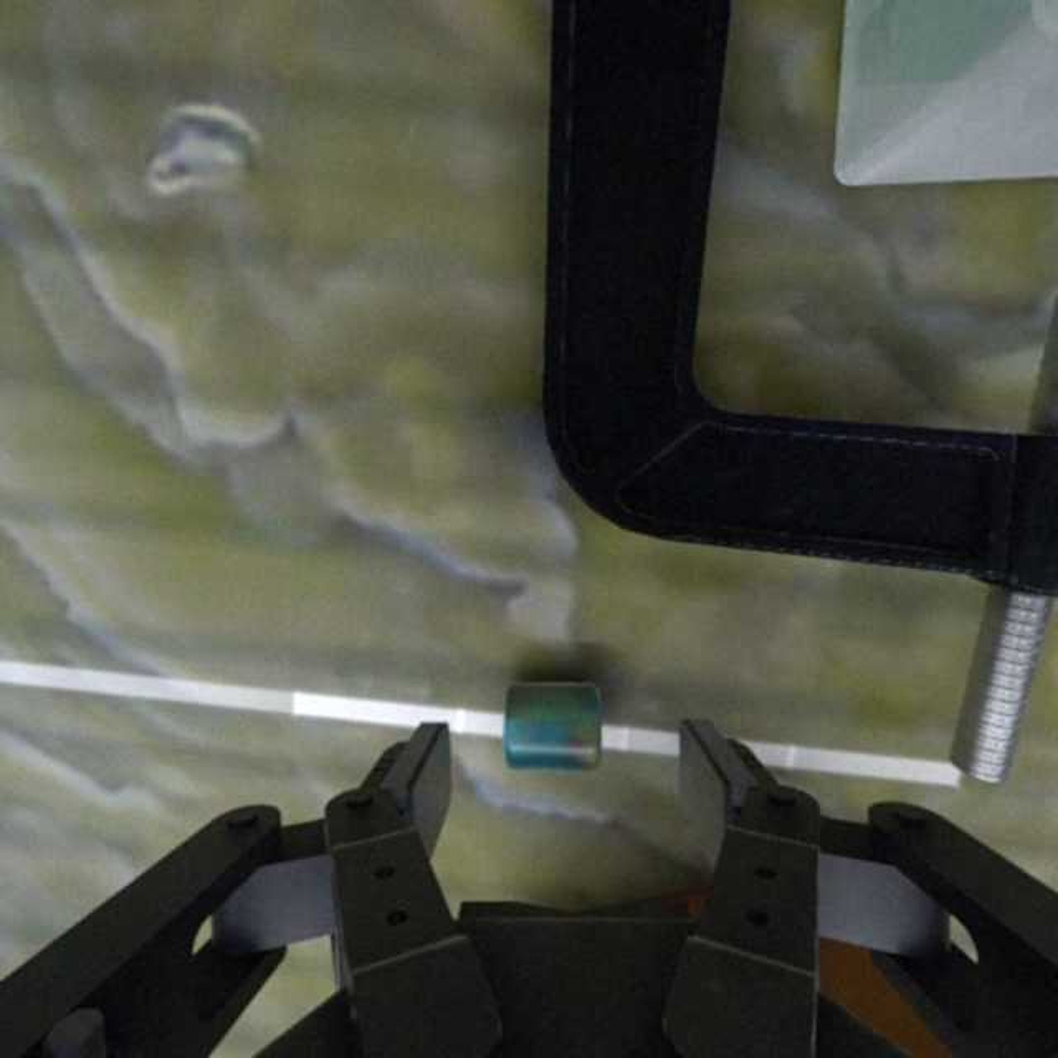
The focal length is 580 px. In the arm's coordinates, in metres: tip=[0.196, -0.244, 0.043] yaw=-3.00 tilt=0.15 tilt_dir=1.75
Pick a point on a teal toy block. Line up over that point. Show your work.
Teal toy block: at (546, 728)
Spot straight below the gripper: (562, 721)
Error right in the image ≈ -0.005 m
Error up in the image ≈ -0.001 m
Image right, in the arm's axes = (cos(yaw), sin(yaw)) = (cos(-3.00), sin(-3.00)) = (-0.990, -0.141)
Image up, in the arm's axes = (-sin(yaw), cos(yaw)) = (0.141, -0.990)
Move = error right · image right + error up · image up = -0.005 · (-0.990, -0.141) + (-0.001) · (0.141, -0.990) = (0.005, 0.002) m
Target = tip + move = (0.196, -0.244) + (0.005, 0.002) = (0.201, -0.242) m
Distance to move = √(0.005² + 0.002²) = 0.005 m
Lined up before the move (within 0.02 m)? 0.005 < 0.02, so yes
